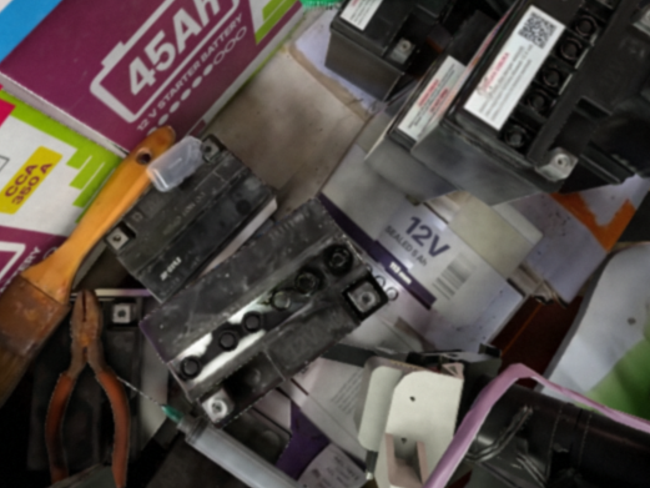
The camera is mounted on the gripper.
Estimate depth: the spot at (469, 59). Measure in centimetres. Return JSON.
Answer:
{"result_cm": 30.3}
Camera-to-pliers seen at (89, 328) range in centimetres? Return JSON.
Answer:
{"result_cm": 28.9}
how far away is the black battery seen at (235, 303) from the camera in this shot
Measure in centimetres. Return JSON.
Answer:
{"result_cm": 22.2}
